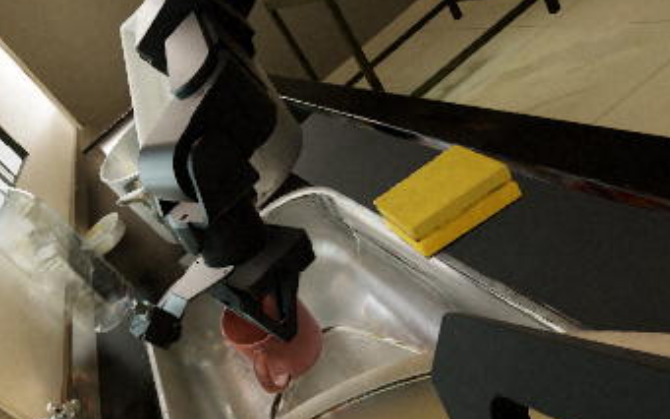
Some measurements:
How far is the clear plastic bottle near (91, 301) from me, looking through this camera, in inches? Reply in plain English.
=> Relative to the camera, the clear plastic bottle near (91, 301) sits at a depth of 25.0 in.
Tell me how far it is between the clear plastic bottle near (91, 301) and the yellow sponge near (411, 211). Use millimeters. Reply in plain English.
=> The yellow sponge near (411, 211) lies at a distance from the clear plastic bottle near (91, 301) of about 491 mm.
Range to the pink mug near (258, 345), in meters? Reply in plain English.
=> Along the camera's viewing axis, the pink mug near (258, 345) is 0.390 m out.
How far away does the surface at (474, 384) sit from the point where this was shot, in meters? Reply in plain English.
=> In this image, the depth of the surface at (474, 384) is roughly 0.083 m.
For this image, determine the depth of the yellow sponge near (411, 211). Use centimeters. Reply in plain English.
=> Relative to the camera, the yellow sponge near (411, 211) sits at a depth of 52.8 cm.
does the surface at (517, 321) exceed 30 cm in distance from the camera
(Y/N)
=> Y
